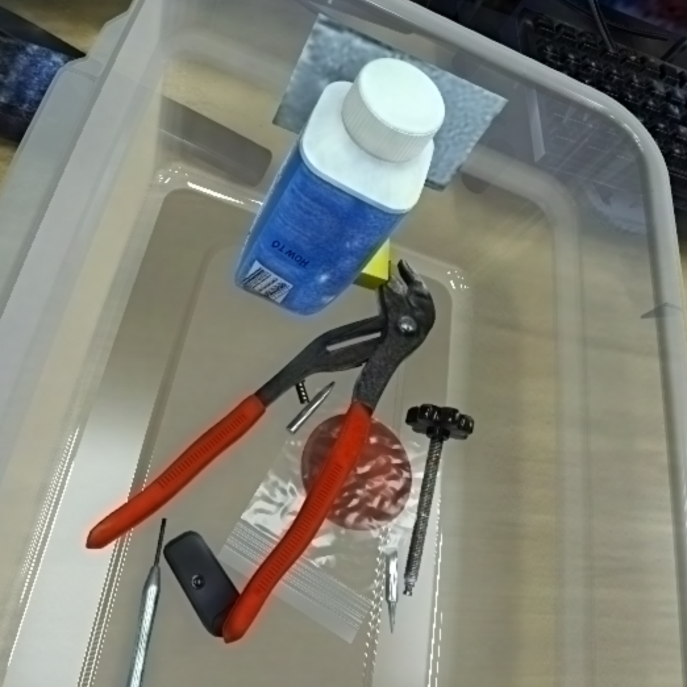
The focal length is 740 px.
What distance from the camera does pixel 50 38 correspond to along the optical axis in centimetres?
41.6

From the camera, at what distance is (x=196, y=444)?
0.343m

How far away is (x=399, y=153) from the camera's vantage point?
30.5cm

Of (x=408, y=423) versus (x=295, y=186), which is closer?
(x=295, y=186)

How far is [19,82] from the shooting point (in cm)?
37.5

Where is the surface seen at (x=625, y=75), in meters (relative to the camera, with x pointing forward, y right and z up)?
(0.542, 0.206, 0.195)

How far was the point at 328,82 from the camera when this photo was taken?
372mm

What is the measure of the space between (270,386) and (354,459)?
0.187ft

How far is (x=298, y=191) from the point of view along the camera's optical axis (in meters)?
0.324

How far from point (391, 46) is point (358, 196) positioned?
0.089 m

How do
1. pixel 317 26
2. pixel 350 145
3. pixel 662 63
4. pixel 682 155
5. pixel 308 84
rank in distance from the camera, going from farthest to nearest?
pixel 662 63 > pixel 682 155 > pixel 308 84 > pixel 317 26 > pixel 350 145

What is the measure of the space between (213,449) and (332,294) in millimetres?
101

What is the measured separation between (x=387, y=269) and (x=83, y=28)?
23.4 centimetres

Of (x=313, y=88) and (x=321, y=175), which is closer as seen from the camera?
(x=321, y=175)

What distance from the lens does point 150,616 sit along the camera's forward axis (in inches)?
12.41

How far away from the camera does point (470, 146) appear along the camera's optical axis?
396 mm

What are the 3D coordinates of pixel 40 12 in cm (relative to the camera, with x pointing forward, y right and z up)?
(43.6, -18.0, 19.6)
